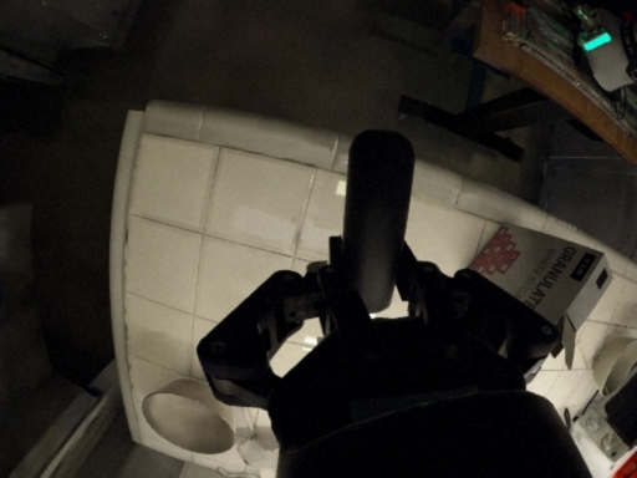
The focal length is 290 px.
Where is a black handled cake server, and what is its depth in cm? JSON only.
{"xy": [386, 182], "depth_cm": 12.2}
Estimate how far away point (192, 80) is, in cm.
110.9
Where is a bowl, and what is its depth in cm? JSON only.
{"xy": [172, 412], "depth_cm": 35.9}
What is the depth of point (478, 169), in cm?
120.9
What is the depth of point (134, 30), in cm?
102.5
